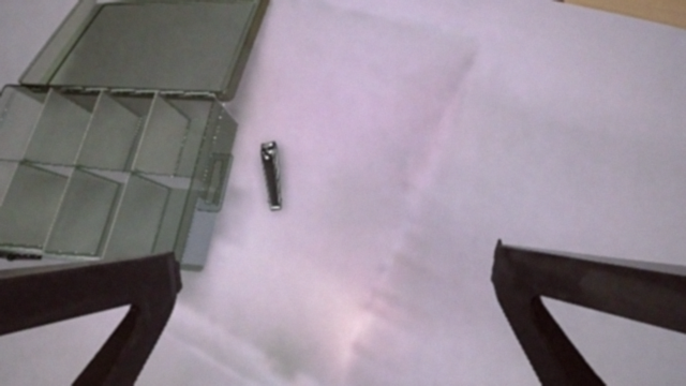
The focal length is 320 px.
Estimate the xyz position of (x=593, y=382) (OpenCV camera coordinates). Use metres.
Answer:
(0.053, 0.040, 0.068)

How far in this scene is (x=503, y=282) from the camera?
90mm

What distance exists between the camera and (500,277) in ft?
0.300

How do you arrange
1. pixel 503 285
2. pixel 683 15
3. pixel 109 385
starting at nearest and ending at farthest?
pixel 109 385 < pixel 503 285 < pixel 683 15

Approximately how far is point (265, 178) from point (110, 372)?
7.15 inches

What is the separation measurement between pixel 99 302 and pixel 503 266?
97 mm

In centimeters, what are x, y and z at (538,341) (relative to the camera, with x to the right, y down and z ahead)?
(4.6, 3.5, 7.5)

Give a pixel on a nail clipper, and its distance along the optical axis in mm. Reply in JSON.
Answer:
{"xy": [269, 161], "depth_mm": 244}

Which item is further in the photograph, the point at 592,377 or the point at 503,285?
the point at 503,285

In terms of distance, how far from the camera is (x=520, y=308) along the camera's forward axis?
82mm

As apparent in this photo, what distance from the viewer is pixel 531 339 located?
0.255 feet

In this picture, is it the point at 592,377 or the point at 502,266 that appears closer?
the point at 592,377

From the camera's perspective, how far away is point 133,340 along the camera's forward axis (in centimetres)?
7.4

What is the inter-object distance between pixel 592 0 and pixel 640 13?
3.9 centimetres

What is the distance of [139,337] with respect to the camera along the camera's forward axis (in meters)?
0.076

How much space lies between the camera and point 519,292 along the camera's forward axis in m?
0.082

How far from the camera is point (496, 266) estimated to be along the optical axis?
9.4 centimetres
